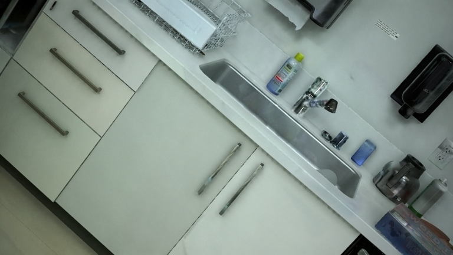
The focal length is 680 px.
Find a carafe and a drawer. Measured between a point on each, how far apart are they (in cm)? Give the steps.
Carafe: pixel (395, 188), depth ≈ 267.5 cm
Drawer: pixel (69, 78), depth ≈ 249.3 cm
Gap across the image ≈ 130.2 cm
Depth gap = 267.5 - 249.3 = 18.2 cm
Straight-line distance = √(gap across the image² + depth gap²) = √(130.2² + 18.2²) = 131.5 cm
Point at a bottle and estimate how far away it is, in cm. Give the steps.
Location: (282, 79)
Edge pixels: (270, 92), (301, 54)
Span in the image = √((301 - 270)² + (92 - 54)²) = 49 px
Real span ≈ 20.0 cm
Depth = focal length · real span / span in the image = 680 · 20.0 / 49 = 277.6 cm
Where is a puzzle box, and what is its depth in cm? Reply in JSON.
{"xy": [405, 242], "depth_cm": 223.7}
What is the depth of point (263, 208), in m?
2.38
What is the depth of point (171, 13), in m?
2.49
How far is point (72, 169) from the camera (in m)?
2.55
